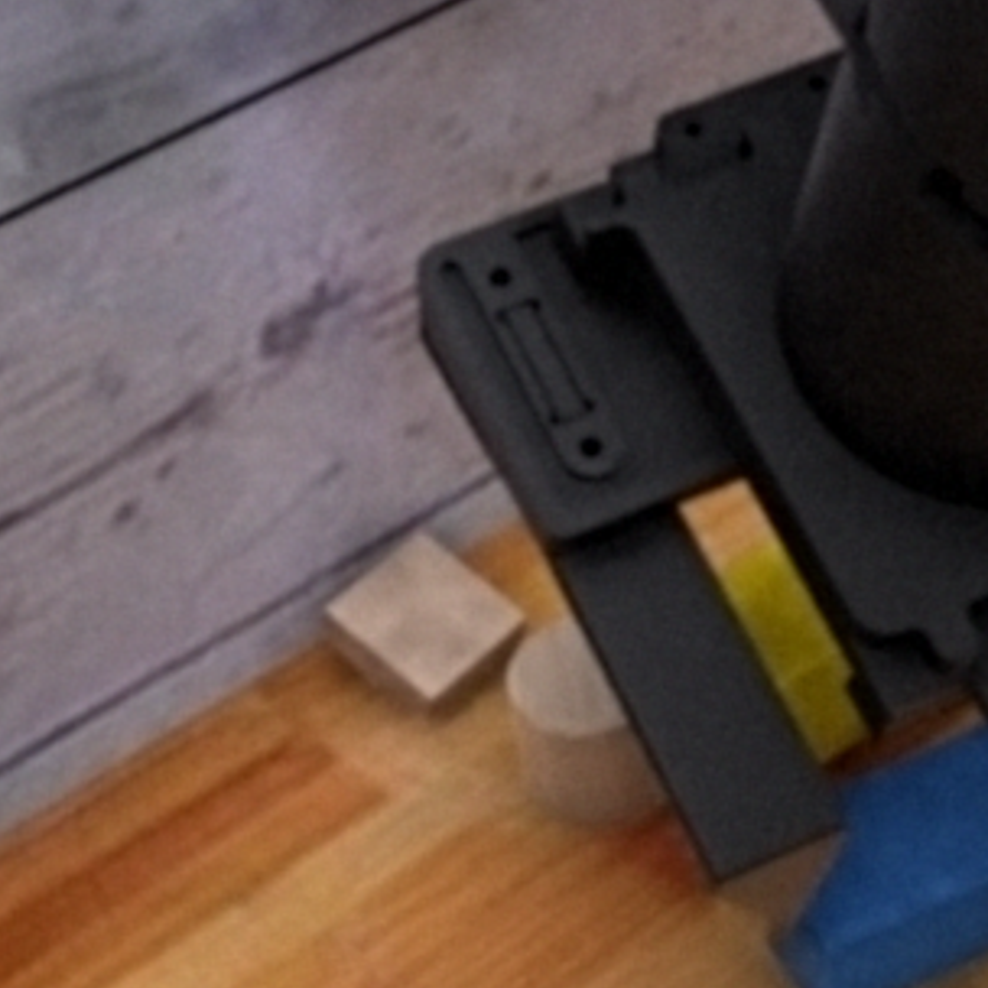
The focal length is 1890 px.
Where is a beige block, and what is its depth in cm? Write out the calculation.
Pixel: (433, 625)
Endpoints: (370, 570), (478, 678)
Size in the image = sqrt((478 - 370)^2 + (678 - 570)^2) = 153 px
Physical size ≈ 3.3 cm
Distance = focal length * physical size / size in the image = 1890 * 3.3 / 153 = 40.8 cm
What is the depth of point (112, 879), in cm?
37.7
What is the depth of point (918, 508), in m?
0.243
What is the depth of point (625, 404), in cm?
26.8
